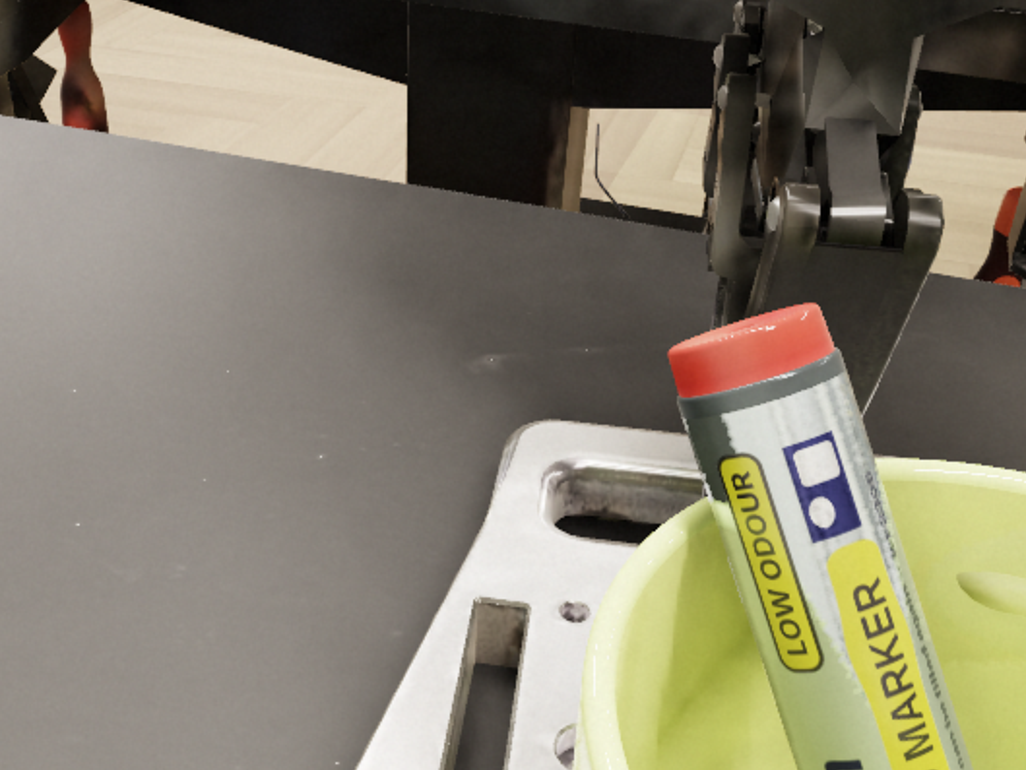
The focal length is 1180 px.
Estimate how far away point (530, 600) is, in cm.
26.1
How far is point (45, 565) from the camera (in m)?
0.300
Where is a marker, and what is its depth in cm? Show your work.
Position in the image: (844, 644)
Opposite edges: (746, 614), (907, 562)
Size in pixels = √((907 − 746)² + (614 − 562)²) = 169 px
Physical size ≈ 1.7 cm
Depth = focal length × physical size ÷ size in pixels = 1180 × 1.7 ÷ 169 = 11.9 cm
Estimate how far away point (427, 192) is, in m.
0.489
